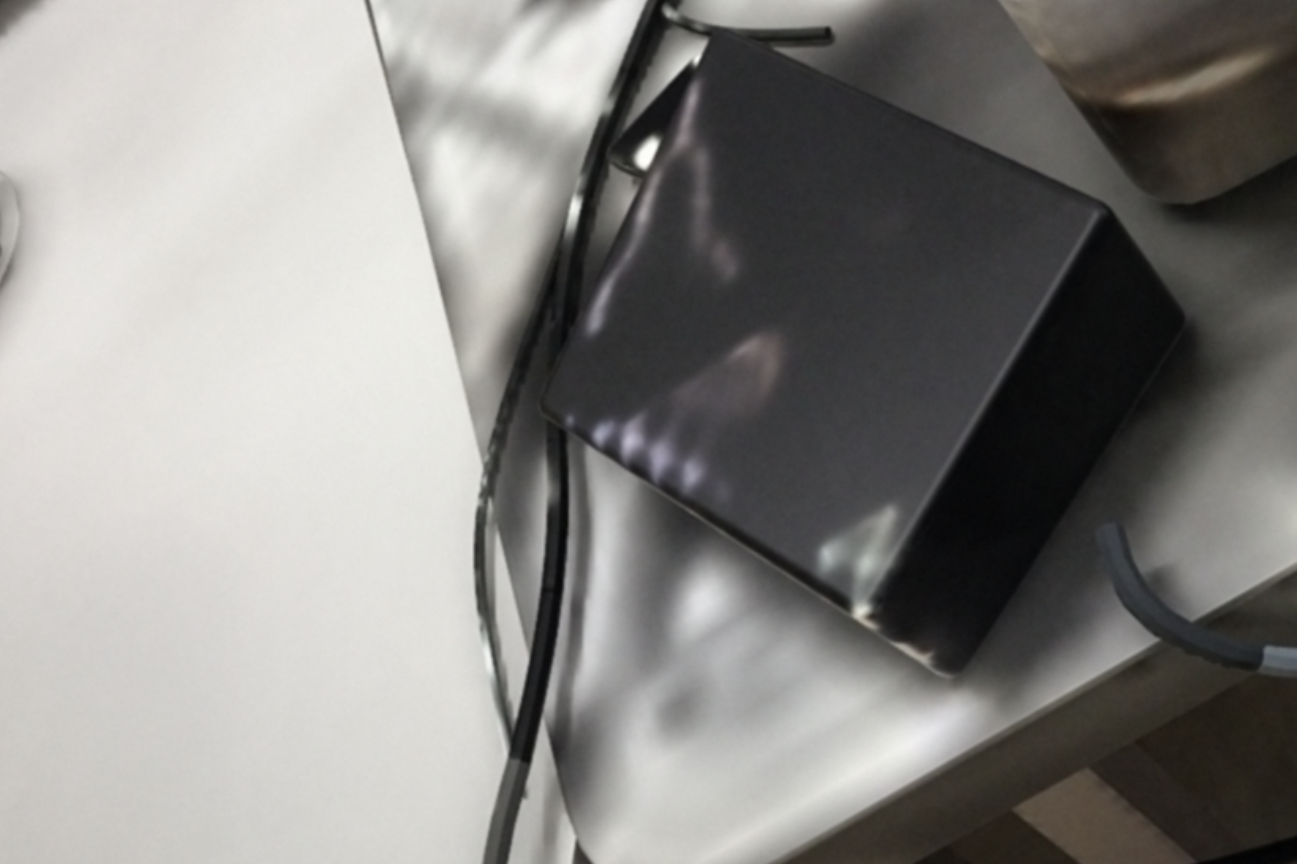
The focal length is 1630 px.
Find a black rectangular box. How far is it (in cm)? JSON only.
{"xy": [831, 239], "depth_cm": 33.6}
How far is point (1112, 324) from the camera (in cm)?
30.8
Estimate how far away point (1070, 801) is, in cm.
52.6
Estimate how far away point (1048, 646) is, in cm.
31.3
